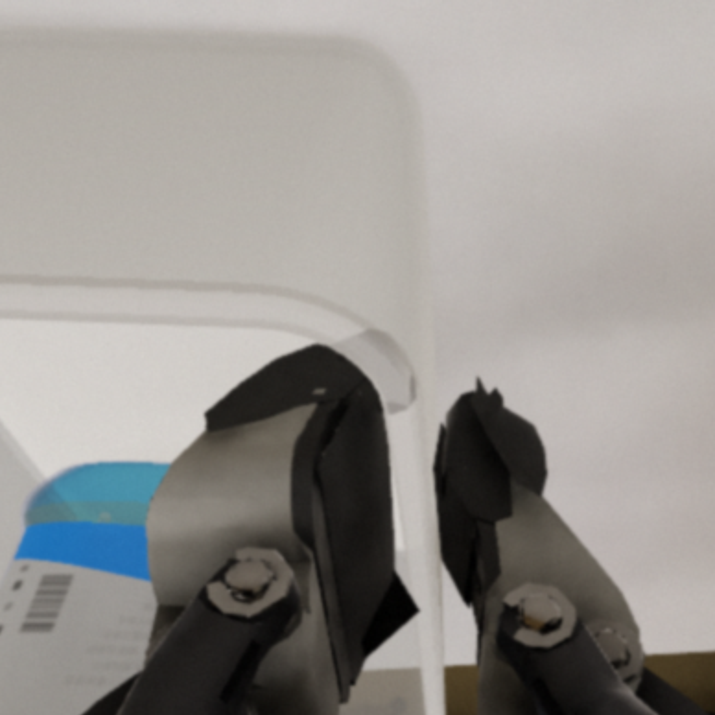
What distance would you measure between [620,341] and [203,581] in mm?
136

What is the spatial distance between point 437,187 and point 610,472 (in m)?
0.117

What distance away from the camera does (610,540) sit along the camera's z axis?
10.03 inches

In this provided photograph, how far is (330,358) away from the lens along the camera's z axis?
0.098 m

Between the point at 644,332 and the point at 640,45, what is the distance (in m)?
0.073

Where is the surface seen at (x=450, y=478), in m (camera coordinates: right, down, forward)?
(0.015, 0.019, 0.108)

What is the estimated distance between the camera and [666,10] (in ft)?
0.431

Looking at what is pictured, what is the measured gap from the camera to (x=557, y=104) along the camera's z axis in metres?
0.147

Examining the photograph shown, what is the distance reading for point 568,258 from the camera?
17.2 centimetres

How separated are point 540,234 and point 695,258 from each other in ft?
0.124

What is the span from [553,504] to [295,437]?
179mm

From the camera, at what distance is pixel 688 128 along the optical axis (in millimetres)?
145

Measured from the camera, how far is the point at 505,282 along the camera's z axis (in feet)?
0.591

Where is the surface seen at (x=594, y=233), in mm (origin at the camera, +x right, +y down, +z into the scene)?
(56, -29, 165)

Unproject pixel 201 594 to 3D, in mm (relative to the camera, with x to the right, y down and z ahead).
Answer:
(-16, 25, 77)

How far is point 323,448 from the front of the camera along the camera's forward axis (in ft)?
0.297

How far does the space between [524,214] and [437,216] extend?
0.020m

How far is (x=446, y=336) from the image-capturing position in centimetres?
19.6
